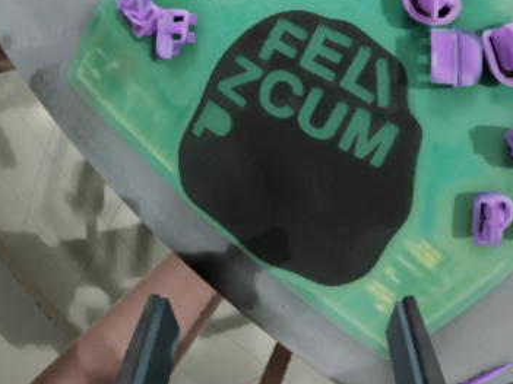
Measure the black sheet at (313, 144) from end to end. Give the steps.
True size: about 12.3 cm
Endpoints: (203, 94), (413, 190)
Size in the image = sqrt((413 - 203)^2 + (190 - 94)^2) = 231 px
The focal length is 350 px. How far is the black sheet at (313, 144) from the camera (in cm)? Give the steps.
Depth = focal length * true size / size in the image = 350 * 12.3 / 231 = 18.6 cm
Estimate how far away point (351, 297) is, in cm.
20.1
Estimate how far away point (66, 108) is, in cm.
22.5
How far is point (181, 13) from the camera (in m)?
0.169
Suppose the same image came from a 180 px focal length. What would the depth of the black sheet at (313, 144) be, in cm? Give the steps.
Depth = focal length * true size / size in the image = 180 * 12.3 / 231 = 9.6 cm
